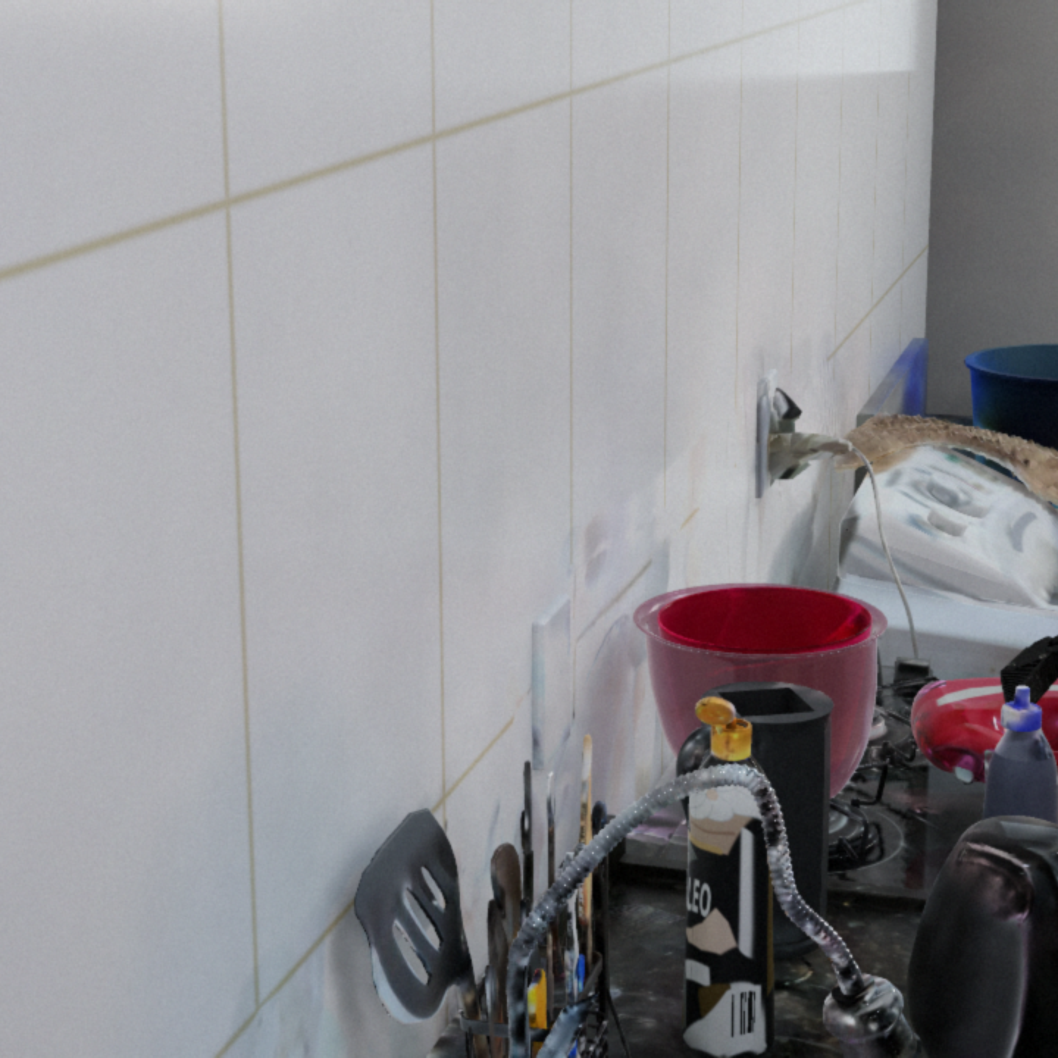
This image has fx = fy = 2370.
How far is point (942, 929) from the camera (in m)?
1.62
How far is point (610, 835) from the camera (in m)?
1.44
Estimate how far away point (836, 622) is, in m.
2.12
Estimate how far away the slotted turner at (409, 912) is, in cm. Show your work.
Actual size ≈ 12.4 cm
Edge pixels: (396, 828), (427, 1020)
Apparent size = √((427 − 396)² + (1020 − 828)²) = 194 px
Depth = focal length × actual size / apparent size = 2370 × 12.4 / 194 = 151.5 cm
